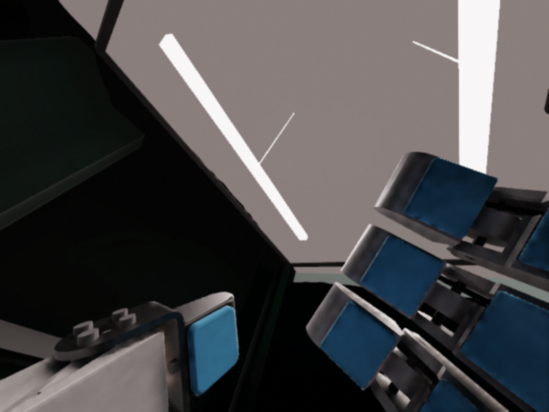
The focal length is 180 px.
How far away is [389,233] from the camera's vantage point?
7.2cm

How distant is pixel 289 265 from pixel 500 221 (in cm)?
201.0

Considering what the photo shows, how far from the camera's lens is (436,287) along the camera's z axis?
0.07 meters

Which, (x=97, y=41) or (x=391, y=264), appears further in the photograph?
(x=97, y=41)

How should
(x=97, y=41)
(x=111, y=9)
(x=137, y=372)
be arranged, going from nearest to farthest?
(x=137, y=372) → (x=111, y=9) → (x=97, y=41)

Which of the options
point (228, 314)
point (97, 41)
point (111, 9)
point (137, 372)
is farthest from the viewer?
point (97, 41)

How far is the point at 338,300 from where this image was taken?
7.5cm

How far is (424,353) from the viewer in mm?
64

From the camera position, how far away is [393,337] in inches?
2.52

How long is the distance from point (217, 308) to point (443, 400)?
75 mm

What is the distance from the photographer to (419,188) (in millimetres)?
63

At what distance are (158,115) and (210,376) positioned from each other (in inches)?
56.23

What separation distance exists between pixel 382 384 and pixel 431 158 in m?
0.09

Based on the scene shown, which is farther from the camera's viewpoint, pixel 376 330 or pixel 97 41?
pixel 97 41

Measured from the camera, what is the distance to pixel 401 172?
69 millimetres

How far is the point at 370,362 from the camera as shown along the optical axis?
6.5cm

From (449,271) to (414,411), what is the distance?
0.155ft

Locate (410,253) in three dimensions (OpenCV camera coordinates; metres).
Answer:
(0.050, 0.017, 0.066)

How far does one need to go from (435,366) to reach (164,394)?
8.7 cm

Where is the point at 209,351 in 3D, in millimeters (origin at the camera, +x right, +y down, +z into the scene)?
(-22, 50, 62)

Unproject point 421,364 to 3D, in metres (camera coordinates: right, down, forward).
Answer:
(0.053, 0.057, 0.065)

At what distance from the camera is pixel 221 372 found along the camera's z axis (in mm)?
64

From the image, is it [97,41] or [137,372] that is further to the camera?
[97,41]
